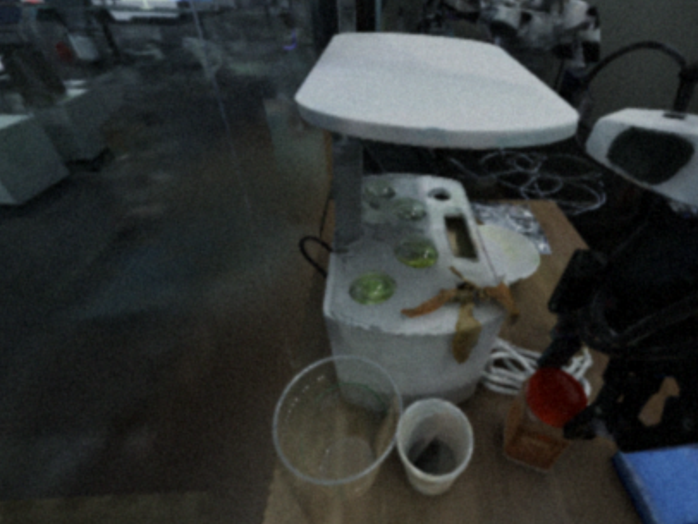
Between the clear plastic tub located at x=329, y=406 and the white planter machine located at x=422, y=67, the one that comes first in depth is the white planter machine.
As far as I can tell, the red lidded spice jar located at x=520, y=423 is 28 cm from the camera.
Measured in 3D, the distance from the clear plastic tub located at x=329, y=406 to point x=602, y=188 is 96 cm.
The scene depth at the blue sponge located at x=681, y=495 is 27 cm.
Measured from the camera, point x=561, y=134 is 17 cm away.
In this photo, of point x=502, y=387 and point x=351, y=71, the more distant one is point x=502, y=387.
Comparing point x=360, y=50 with point x=602, y=188, the nearer to the camera is point x=360, y=50.
The depth of point x=477, y=509 is 30 cm.
